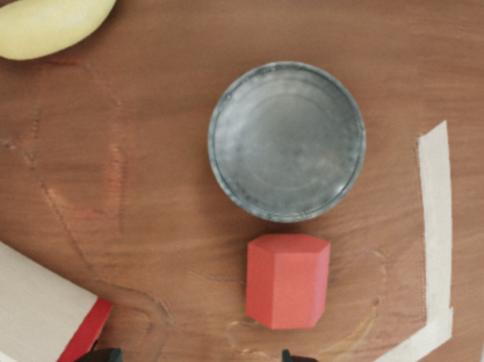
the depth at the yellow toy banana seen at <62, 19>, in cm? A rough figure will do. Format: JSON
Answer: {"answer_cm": 17}
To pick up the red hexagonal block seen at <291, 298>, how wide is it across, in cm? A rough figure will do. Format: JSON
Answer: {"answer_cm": 4}
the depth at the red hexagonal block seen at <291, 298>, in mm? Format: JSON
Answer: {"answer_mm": 179}
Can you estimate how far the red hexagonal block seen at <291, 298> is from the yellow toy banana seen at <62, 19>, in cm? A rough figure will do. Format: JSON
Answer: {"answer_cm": 18}
